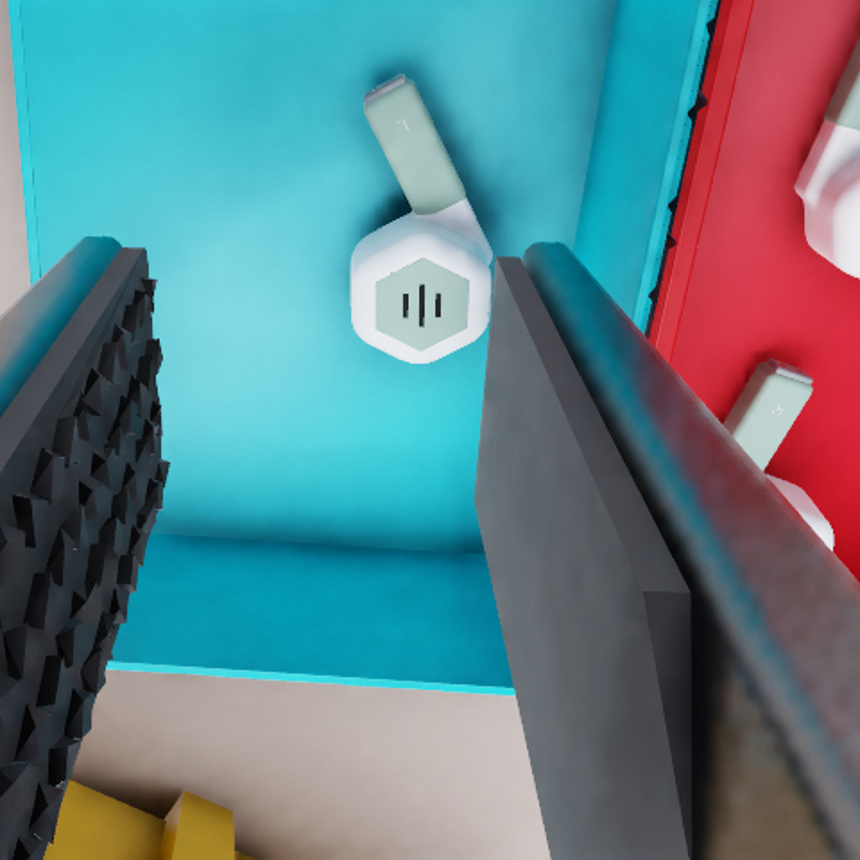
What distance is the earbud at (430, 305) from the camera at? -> around 11.8 centimeters
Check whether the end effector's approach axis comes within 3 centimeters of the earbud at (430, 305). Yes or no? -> yes
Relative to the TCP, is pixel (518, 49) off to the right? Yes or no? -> yes
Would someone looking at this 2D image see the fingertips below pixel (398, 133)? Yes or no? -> yes
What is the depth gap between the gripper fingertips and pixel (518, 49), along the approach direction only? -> around 4.1 centimeters
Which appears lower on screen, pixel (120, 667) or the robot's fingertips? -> pixel (120, 667)
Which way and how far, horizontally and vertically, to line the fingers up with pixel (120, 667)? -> left by 2.5 centimeters, down by 4.5 centimeters
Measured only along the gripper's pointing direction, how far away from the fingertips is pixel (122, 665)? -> around 1.3 centimeters
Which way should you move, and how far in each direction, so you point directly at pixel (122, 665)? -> left by 2.5 centimeters, down by 4.5 centimeters
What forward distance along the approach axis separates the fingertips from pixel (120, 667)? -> around 1.3 centimeters
